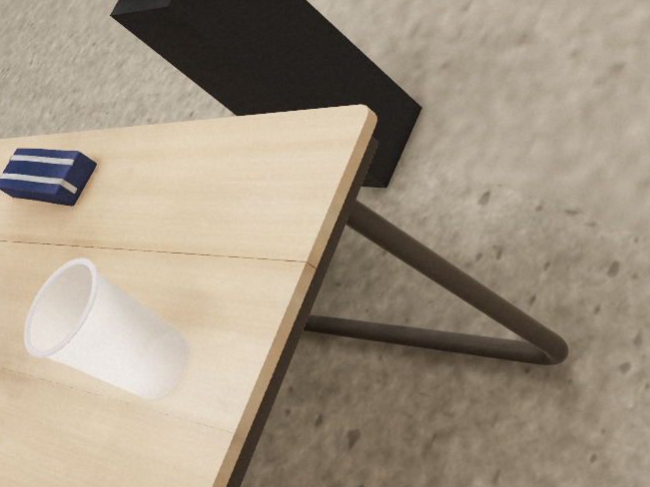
Which has the larger depth value, the white tub at [106, 338] or point [323, 97]?
point [323, 97]
Depth of point [178, 414] from the viewer (millimeters)?
903 mm
How far away does point [341, 154] sit from the point where this was shot (millimeters)?
929 mm
Check: point [204, 297] nearer than 520 mm to camera? Answer yes or no.
no
Estimate depth: point [137, 283]. Use millimeters.
1042 mm
In this picture, how far from the camera is point [309, 258] (millimeters)?
892 mm
